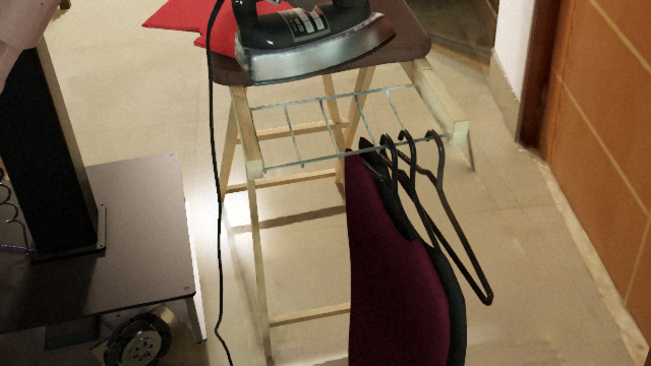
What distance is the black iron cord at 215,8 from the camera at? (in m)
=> The distance from the camera to the black iron cord at 215,8 is 1.10 meters.
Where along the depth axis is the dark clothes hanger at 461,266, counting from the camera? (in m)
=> The camera sees the dark clothes hanger at 461,266 at a depth of 1.17 meters.
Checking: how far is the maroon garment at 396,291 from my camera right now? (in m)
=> The z-distance from the camera to the maroon garment at 396,291 is 1.25 meters.
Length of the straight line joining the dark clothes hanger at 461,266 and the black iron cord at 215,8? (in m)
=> From the dark clothes hanger at 461,266 to the black iron cord at 215,8 it is 0.52 meters.
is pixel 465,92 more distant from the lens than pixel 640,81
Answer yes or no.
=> Yes
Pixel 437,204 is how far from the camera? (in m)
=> Pixel 437,204 lies at roughly 2.40 meters from the camera.
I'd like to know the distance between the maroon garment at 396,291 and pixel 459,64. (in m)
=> As the crow flies, the maroon garment at 396,291 to pixel 459,64 is 1.95 meters.
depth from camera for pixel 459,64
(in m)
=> The z-distance from the camera to pixel 459,64 is 3.04 meters.
